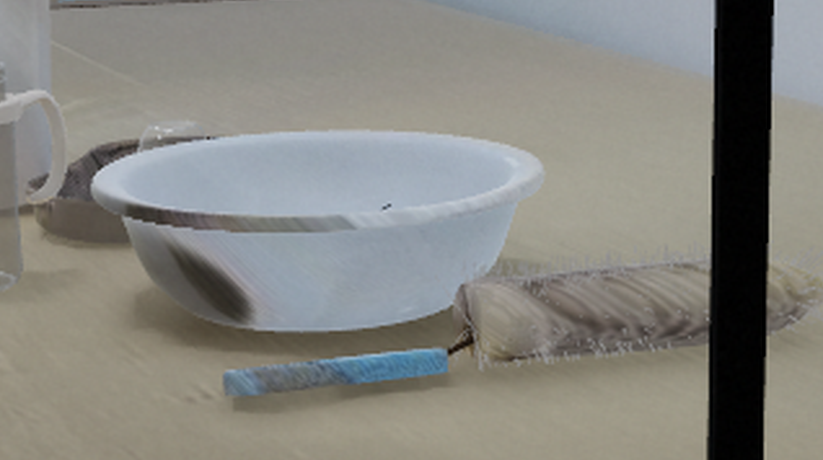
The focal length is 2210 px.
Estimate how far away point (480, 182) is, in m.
1.043
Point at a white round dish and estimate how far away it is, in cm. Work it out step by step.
Position in the image: (262, 223)
Endpoints: (126, 231), (507, 231)
Span in pixels = 507 − 126 = 381 px
Physical span ≈ 16.4 cm
Depth = focal length × physical span / span in pixels = 2210 × 16.4 / 381 = 95.1 cm
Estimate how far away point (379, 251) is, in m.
0.923
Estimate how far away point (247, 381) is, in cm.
83.8
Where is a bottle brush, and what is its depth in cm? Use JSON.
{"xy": [640, 301], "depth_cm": 89.7}
